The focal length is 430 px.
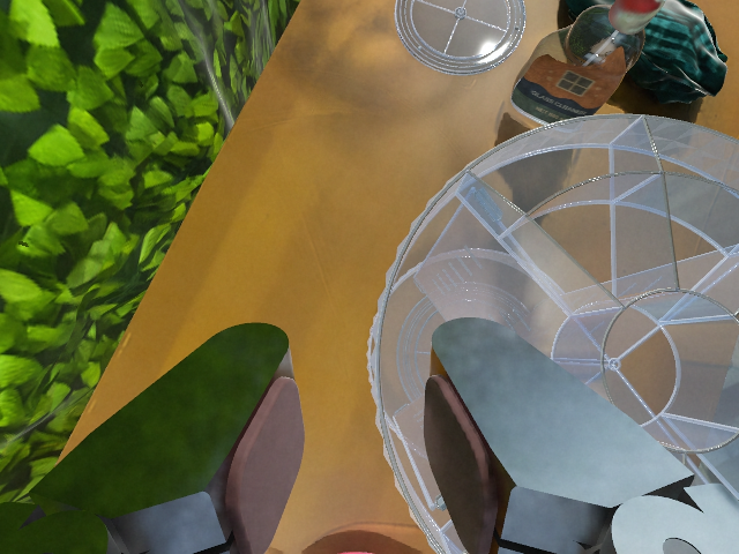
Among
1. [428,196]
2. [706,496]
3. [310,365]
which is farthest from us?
[428,196]

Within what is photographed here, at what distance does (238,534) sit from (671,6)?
0.68 m

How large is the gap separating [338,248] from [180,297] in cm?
18.7

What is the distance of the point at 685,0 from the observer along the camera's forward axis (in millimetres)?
529

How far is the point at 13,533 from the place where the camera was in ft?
0.21

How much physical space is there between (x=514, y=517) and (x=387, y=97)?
527 millimetres

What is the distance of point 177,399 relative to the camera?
0.285 feet

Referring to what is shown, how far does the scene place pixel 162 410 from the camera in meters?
0.09

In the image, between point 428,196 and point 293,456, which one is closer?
point 293,456

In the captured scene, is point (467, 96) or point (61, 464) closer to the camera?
point (61, 464)

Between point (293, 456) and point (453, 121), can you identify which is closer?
point (293, 456)

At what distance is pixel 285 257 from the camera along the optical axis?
49.5cm

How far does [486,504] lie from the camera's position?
0.07 m

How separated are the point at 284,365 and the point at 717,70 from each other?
0.59 m

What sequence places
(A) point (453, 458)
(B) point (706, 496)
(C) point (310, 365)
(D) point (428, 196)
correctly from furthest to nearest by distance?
(D) point (428, 196)
(C) point (310, 365)
(A) point (453, 458)
(B) point (706, 496)

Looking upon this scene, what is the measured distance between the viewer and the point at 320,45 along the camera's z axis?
1.776 ft

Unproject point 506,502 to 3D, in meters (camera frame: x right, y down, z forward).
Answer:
(0.023, 0.038, 0.072)

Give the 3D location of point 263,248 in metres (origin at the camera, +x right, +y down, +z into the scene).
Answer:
(-0.122, -0.033, 0.497)

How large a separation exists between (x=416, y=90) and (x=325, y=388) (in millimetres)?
373

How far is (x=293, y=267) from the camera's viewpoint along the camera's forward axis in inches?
19.42

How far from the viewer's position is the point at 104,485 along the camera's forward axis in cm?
7.1

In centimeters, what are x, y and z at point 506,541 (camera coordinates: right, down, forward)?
(2.5, 4.8, 7.8)

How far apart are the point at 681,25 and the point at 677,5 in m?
0.06
